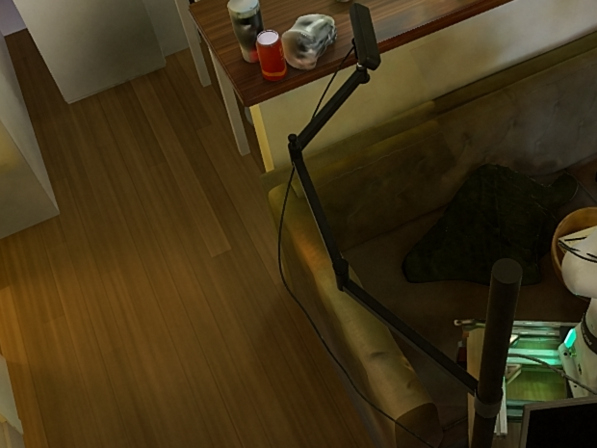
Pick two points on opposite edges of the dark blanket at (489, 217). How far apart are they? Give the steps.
Physical size: about 37.7 cm
Opposite edges: (487, 285), (491, 162)
Apparent size = sqrt((491 - 487)^2 + (285 - 162)^2) = 123 px
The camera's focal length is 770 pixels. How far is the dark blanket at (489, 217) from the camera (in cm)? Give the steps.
Depth = focal length * physical size / apparent size = 770 * 37.7 / 123 = 236.0 cm
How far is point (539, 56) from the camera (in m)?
2.449
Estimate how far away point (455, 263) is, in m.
2.274
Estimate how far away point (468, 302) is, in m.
2.217
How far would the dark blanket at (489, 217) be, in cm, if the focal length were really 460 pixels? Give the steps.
Depth = focal length * physical size / apparent size = 460 * 37.7 / 123 = 141.0 cm
